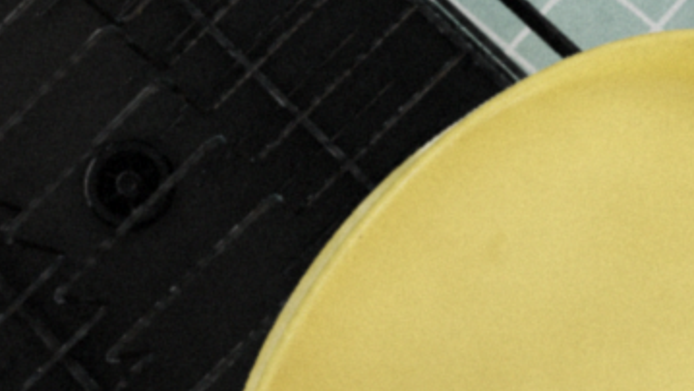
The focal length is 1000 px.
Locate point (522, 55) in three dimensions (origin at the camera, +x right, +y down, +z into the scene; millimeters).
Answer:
(78, -62, 460)

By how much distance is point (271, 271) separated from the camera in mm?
439

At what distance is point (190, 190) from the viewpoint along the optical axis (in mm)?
448

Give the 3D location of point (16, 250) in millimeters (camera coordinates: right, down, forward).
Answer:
(-153, 25, 449)

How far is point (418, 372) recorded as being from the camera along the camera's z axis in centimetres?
19.1

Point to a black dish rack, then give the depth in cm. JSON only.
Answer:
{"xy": [72, 233], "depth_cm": 44.9}

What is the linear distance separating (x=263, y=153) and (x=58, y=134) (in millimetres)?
105

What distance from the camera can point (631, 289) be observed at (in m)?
0.216

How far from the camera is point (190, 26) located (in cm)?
46.0

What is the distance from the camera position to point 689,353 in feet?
0.753

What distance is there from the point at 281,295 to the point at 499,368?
0.798 feet

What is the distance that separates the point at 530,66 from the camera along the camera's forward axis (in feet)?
1.507

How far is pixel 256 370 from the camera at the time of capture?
160mm

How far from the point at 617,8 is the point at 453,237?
0.994 ft
